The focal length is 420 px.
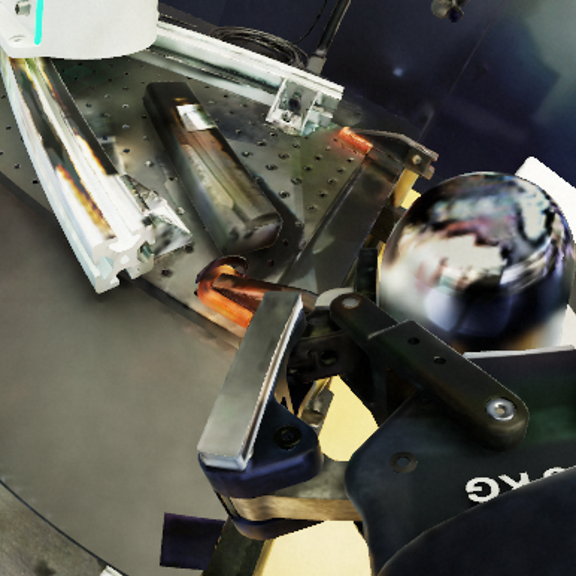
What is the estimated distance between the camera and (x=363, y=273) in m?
0.137

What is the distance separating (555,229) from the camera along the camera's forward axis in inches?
4.12

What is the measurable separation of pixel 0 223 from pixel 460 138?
192.0cm

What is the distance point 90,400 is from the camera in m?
0.203

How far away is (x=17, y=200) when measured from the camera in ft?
0.863

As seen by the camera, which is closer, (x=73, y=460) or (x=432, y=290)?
(x=432, y=290)

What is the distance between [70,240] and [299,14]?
6.091 ft

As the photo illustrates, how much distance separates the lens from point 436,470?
0.067 m

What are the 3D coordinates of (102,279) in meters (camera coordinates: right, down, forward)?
(-0.107, -0.002, 0.225)

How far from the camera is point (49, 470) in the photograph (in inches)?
6.81

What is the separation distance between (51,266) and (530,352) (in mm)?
263

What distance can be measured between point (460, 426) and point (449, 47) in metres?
1.881

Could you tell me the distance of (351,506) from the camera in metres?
0.074

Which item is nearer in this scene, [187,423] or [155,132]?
[187,423]

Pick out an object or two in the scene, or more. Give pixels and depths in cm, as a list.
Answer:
- black block (211, 190): 27.0 cm

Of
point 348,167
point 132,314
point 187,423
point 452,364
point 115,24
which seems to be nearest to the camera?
point 452,364

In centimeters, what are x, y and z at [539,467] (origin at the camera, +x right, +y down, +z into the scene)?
(4.3, 3.4, 6.1)

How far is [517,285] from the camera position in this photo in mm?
96
